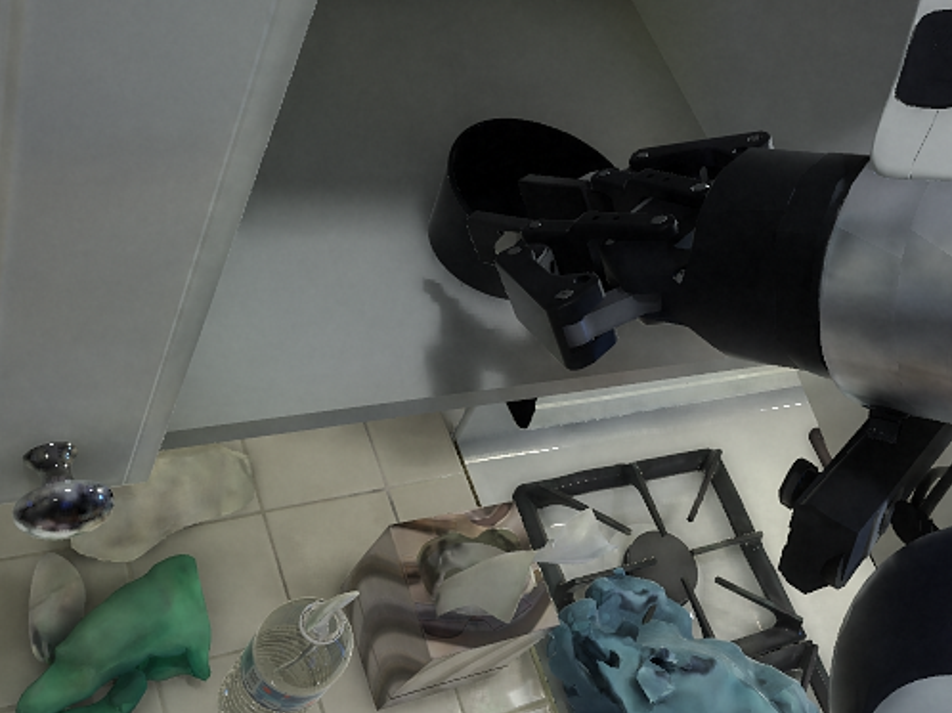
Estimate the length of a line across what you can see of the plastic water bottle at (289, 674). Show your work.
True size: about 6.2 cm
Edge pixels: (250, 640), (318, 699)
Apparent size = sqrt((318 - 250)^2 + (699 - 640)^2) = 90 px
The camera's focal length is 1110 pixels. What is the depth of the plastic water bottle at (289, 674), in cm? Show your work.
Distance = focal length * true size / apparent size = 1110 * 6.2 / 90 = 76.5 cm
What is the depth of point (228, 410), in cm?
44.1
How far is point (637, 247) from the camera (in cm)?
39.1
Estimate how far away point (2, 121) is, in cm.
23.6
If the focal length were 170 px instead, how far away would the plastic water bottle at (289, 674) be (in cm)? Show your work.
Distance = focal length * true size / apparent size = 170 * 6.2 / 90 = 11.7 cm
